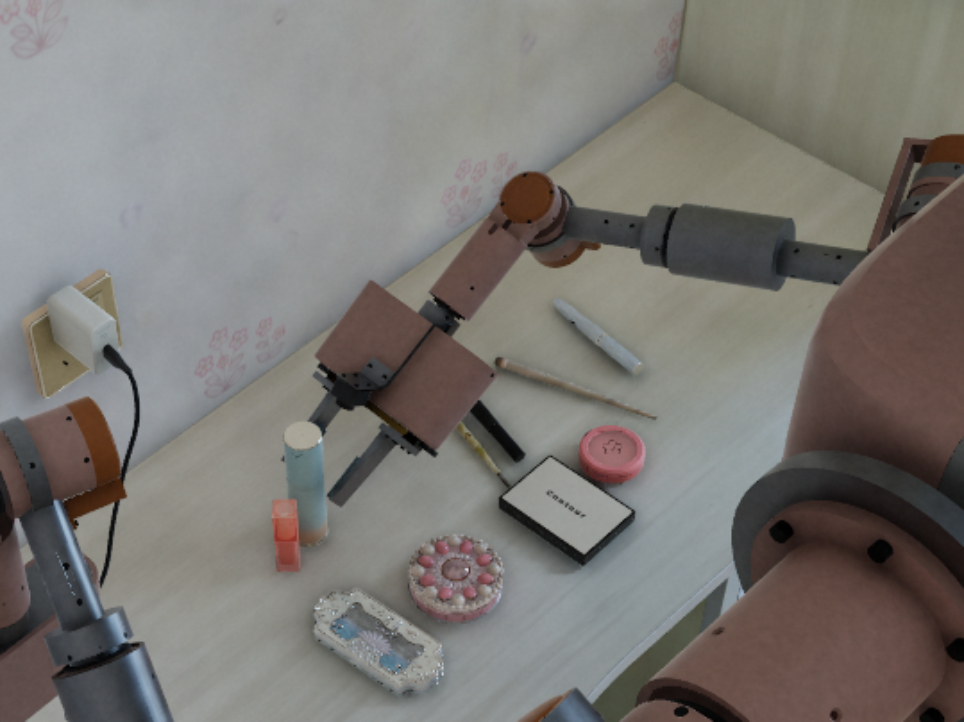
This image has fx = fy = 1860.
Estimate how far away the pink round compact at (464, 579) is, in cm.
156.3
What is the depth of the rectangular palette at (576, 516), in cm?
170.5
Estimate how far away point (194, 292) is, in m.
1.628
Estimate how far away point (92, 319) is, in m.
1.459
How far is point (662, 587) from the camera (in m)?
1.590
